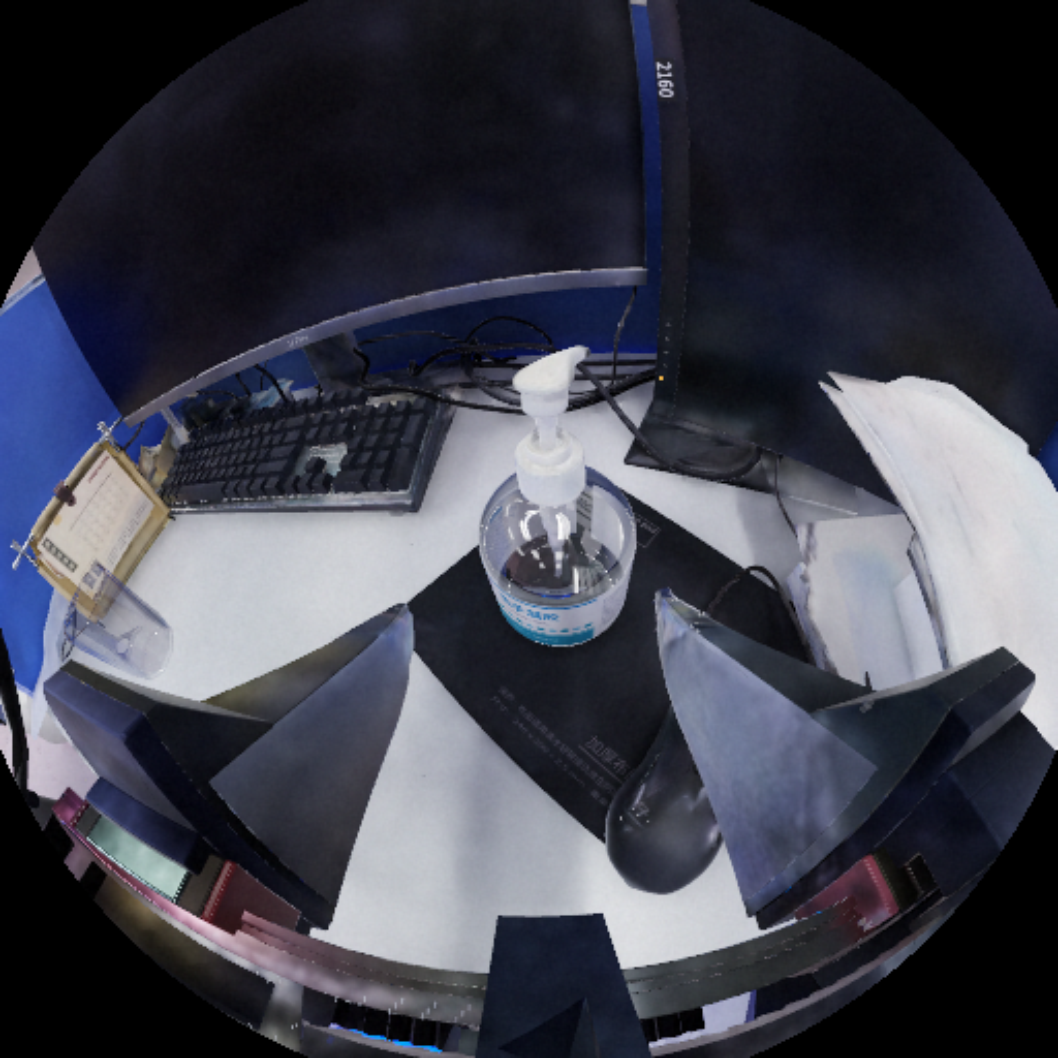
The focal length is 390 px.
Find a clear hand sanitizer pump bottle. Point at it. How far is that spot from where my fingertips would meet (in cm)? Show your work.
Where the fingertips would meet: at (538, 623), depth ≈ 9.9 cm
Clear hand sanitizer pump bottle: at (573, 600), depth ≈ 18.6 cm
Ahead = object depth - fingertip depth = 18.6 - 9.9 = 8.7 cm
Right of the fingertips ≈ 1.9 cm
Down from the fingertips ≈ 1.0 cm
Distance = sqrt(ahead^2 + right^2 + down^2) = sqrt(8.7^2 + 1.9^2 + 1.0^2) = 9.0 cm
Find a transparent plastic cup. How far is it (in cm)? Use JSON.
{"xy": [104, 602], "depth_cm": 18.4}
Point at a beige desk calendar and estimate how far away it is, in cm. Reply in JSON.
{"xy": [100, 515], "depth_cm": 28.4}
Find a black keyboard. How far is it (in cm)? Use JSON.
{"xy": [395, 441], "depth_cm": 31.8}
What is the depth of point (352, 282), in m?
0.256
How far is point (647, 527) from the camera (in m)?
0.290
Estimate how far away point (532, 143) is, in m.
0.184
